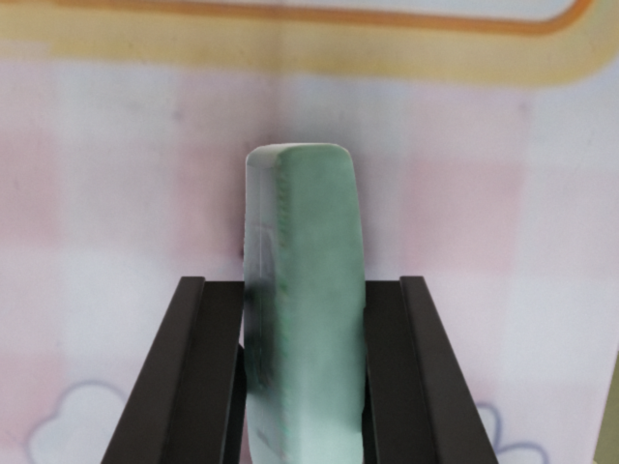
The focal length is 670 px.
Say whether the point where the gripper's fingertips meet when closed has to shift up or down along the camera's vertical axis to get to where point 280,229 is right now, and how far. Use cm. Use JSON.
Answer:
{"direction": "up", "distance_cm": 2.0}

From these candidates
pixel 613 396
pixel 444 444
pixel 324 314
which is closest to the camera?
pixel 444 444

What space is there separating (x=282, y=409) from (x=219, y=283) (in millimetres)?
26

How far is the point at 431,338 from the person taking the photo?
111mm

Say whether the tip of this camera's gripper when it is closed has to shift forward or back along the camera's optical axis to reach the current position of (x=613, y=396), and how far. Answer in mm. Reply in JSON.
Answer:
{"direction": "forward", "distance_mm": 428}

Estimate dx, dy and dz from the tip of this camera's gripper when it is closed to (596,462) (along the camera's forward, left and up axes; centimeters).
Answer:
(44.2, -24.7, -17.9)

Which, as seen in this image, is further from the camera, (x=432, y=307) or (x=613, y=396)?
(x=613, y=396)

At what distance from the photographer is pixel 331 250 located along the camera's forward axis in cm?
11.3

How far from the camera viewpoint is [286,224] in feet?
0.36

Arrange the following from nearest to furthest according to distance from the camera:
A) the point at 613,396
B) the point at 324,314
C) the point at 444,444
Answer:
the point at 444,444
the point at 324,314
the point at 613,396

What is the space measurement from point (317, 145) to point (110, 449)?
5.7 centimetres

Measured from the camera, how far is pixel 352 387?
0.392ft

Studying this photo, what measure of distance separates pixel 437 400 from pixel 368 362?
0.047ft

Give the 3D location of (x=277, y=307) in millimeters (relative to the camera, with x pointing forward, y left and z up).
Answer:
(115, 6, -13)

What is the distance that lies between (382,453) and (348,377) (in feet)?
0.09

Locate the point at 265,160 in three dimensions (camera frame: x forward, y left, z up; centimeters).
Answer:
(11.5, 0.8, 1.2)

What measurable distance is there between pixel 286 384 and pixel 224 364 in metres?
0.01

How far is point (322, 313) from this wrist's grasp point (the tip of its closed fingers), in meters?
0.02

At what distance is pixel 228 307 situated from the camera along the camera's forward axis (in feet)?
0.39

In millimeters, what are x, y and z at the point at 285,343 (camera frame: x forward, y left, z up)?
(115, 4, -19)

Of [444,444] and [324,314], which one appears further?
[324,314]

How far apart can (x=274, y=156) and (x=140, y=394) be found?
0.143 feet

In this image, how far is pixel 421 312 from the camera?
0.382ft

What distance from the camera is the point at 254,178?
12.0 centimetres

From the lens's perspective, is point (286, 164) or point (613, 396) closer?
point (286, 164)

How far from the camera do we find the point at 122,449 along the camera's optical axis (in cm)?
9.1

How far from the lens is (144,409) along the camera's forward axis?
9.7 centimetres
